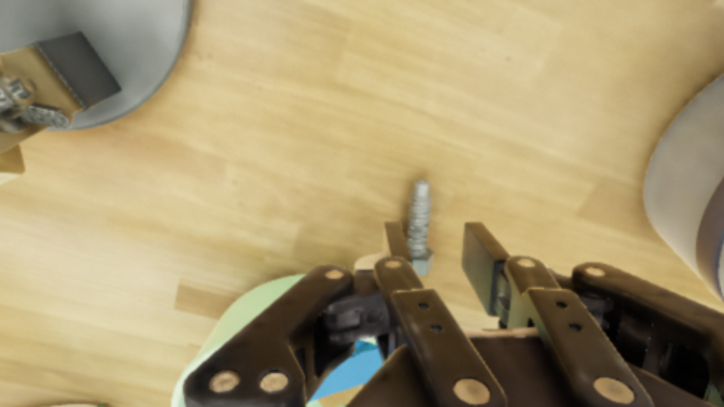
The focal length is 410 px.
Hey, which is nearer the camera, the spot at [308, 288] or the grey screw @ [416, 210]?
The spot at [308, 288] is closer.
Find the difference in distance from the camera, the spot at [31, 5] versus the spot at [235, 370]. Measure in centimetres.
Looks like 8 cm.
Work out how far the spot at [704, 208] is from the camera's viewpoint. Measure in centimetres.
It's 17 cm away.
How distant is the spot at [472, 252] from the grey screw @ [416, 210], in centimetres?
It comes to 5 cm.
